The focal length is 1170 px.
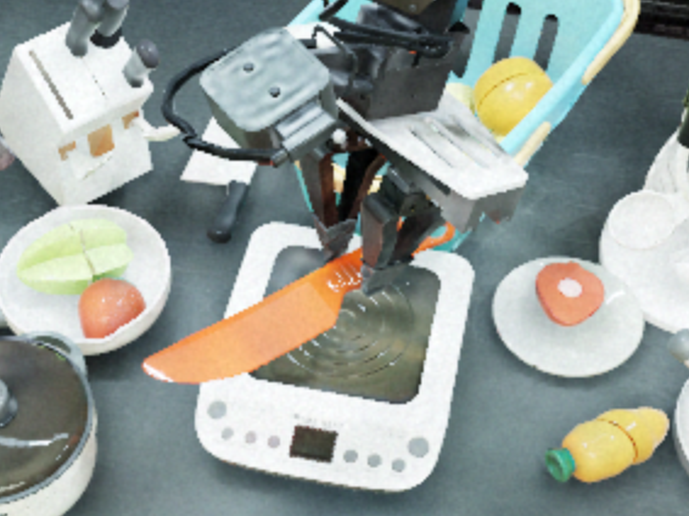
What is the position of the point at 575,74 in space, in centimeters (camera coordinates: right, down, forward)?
(14.9, -11.7, 77.2)

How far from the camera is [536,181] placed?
2.924ft

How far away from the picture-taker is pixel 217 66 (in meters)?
0.532

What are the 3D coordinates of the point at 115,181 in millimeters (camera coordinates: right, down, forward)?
(-167, -55, 860)

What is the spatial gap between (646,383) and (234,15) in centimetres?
46.7

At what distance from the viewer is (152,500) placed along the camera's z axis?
70.9cm

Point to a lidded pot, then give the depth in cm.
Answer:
(8, 441), 65.4 cm

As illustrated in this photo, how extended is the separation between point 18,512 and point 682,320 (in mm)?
451

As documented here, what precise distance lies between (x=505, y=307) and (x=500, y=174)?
0.254m

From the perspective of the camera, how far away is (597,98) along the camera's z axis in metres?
0.951

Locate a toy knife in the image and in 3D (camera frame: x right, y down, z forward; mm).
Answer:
(271,339), at (-40, 44, 633)

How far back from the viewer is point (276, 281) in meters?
0.777

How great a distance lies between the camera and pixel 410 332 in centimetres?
75.4

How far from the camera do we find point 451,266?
2.593 feet

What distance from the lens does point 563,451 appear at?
0.710m
